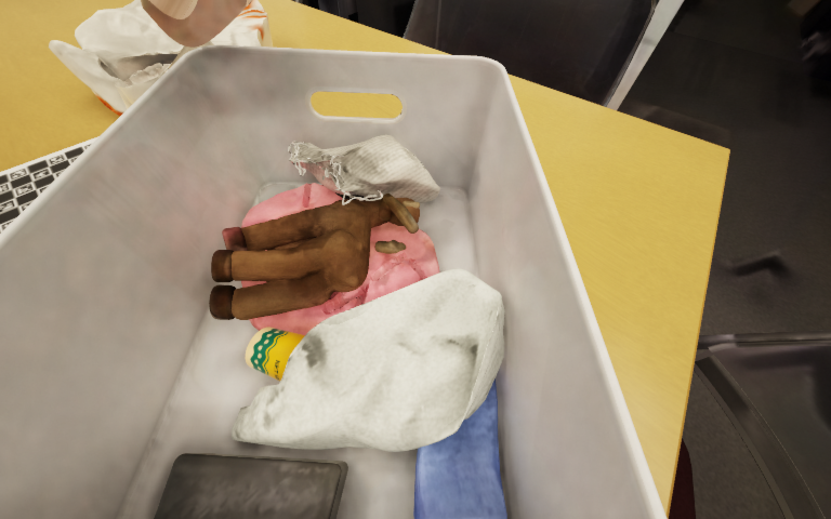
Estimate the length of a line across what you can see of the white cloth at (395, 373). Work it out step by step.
Real span ≈ 21.5 cm
Opposite edges: (232, 440), (502, 331)
Apparent span = √((502 - 232)² + (440 - 331)²) = 291 px
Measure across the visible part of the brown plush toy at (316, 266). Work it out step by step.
Real span ≈ 8.8 cm
Opposite edges: (303, 211), (325, 301)
Apparent span = √((325 - 303)² + (301 - 211)²) = 93 px
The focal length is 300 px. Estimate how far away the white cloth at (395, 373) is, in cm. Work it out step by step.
Depth = focal length · real span / apparent span = 300 · 21.5 / 291 = 22.2 cm
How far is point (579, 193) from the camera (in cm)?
41.2
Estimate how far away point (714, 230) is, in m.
0.38
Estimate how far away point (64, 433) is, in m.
0.17
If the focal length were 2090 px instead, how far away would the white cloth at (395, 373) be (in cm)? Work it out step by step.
Depth = focal length · real span / apparent span = 2090 · 21.5 / 291 = 154.4 cm
